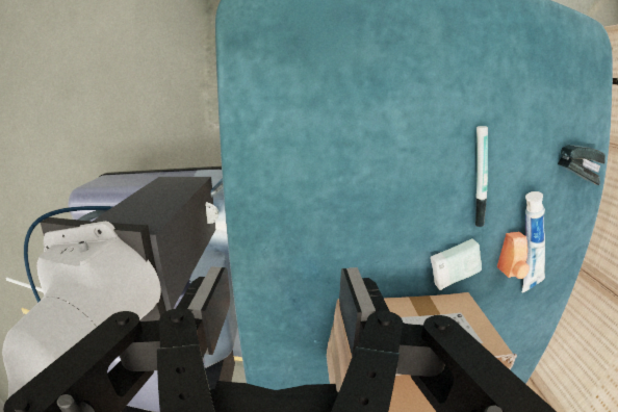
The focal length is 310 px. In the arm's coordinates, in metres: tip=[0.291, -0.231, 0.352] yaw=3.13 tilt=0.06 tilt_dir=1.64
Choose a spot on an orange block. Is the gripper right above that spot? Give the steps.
Orange block: at (511, 262)
Going straight down, the gripper lands at: (289, 164)
Gap right in the picture: about 0.343 m
Gap up in the picture: about -0.151 m
Picture right, in the arm's axes = (cos(yaw), sin(yaw)) = (cos(3.13), sin(3.13)) = (-1.000, 0.012)
Picture up, in the arm's axes = (-sin(yaw), cos(yaw)) = (-0.012, -1.000)
Move = gap right * picture right + gap up * picture up = 0.343 * (-1.000, 0.012) + (-0.151) * (-0.012, -1.000) = (-0.341, 0.155) m
New position = tip + move = (0.291, -0.231) + (-0.341, 0.155) = (-0.050, -0.076) m
Distance to move = sqrt((-0.341)^2 + 0.155^2) = 0.375 m
Lined up (within 0.02 m)? 0.375 >= 0.02, so no
